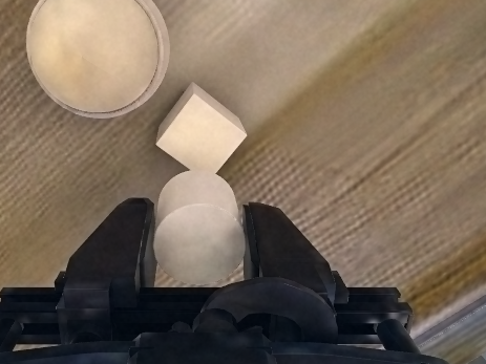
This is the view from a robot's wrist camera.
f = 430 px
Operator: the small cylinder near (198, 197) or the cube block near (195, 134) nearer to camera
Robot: The small cylinder
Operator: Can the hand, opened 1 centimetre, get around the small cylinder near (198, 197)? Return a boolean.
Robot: False
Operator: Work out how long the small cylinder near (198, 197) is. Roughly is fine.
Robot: Approx. 4 centimetres
